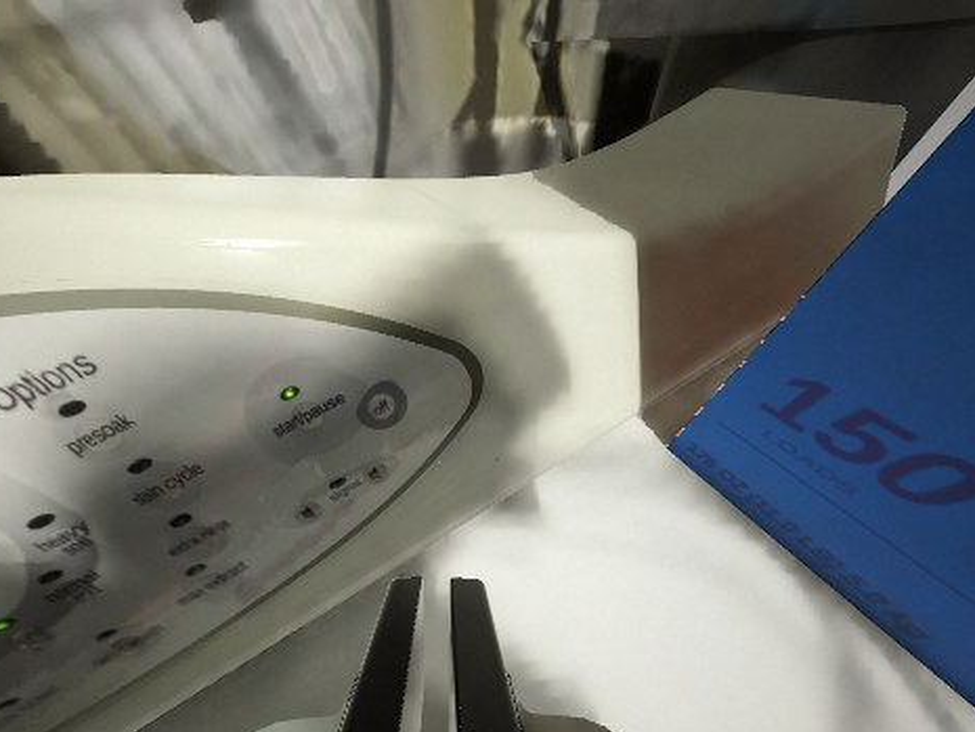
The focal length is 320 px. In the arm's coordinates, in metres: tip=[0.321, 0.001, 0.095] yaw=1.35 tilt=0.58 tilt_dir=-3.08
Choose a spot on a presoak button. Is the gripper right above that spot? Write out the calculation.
Presoak button: pixel (93, 433)
Going straight down, the gripper lands at: (476, 621)
Error right in the picture ≈ -0.094 m
Error up in the picture ≈ 0.044 m
Picture right, in the arm's axes = (cos(yaw), sin(yaw)) = (cos(1.35), sin(1.35)) = (0.219, 0.976)
Picture up, in the arm's axes = (-sin(yaw), cos(yaw)) = (-0.976, 0.219)
Move = error right × picture right + error up × picture up = -0.094 × (0.219, 0.976) + 0.044 × (-0.976, 0.219) = (-0.064, -0.082) m
Goal = tip + move = (0.321, 0.001) + (-0.064, -0.082) = (0.257, -0.081) m
Length of the move = √((-0.064)² + (-0.082)²) = 0.104 m
Lined up (within 0.02 m)? 0.104 ≥ 0.02, so no
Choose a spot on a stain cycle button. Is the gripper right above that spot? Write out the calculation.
Stain cycle button: pixel (162, 489)
Going straight down, the gripper lands at: (476, 621)
Error right in the picture ≈ -0.089 m
Error up in the picture ≈ 0.034 m
Picture right, in the arm's axes = (cos(yaw), sin(yaw)) = (cos(1.35), sin(1.35)) = (0.219, 0.976)
Picture up, in the arm's axes = (-sin(yaw), cos(yaw)) = (-0.976, 0.219)
Move = error right × picture right + error up × picture up = -0.089 × (0.219, 0.976) + 0.034 × (-0.976, 0.219) = (-0.053, -0.079) m
Goal = tip + move = (0.321, 0.001) + (-0.053, -0.079) = (0.268, -0.078) m
Length of the move = √((-0.053)² + (-0.079)²) = 0.095 m
Lined up (within 0.02 m)? 0.095 ≥ 0.02, so no
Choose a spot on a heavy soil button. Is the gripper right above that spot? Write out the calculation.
Heavy soil button: pixel (63, 542)
Going straight down, the gripper lands at: (476, 621)
Error right in the picture ≈ -0.114 m
Error up in the picture ≈ 0.020 m
Picture right, in the arm's axes = (cos(yaw), sin(yaw)) = (cos(1.35), sin(1.35)) = (0.219, 0.976)
Picture up, in the arm's axes = (-sin(yaw), cos(yaw)) = (-0.976, 0.219)
Move = error right × picture right + error up × picture up = -0.114 × (0.219, 0.976) + 0.020 × (-0.976, 0.219) = (-0.044, -0.107) m
Goal = tip + move = (0.321, 0.001) + (-0.044, -0.107) = (0.277, -0.106) m
Length of the move = √((-0.044)² + (-0.107)²) = 0.116 m
Lined up (within 0.02 m)? 0.116 ≥ 0.02, so no
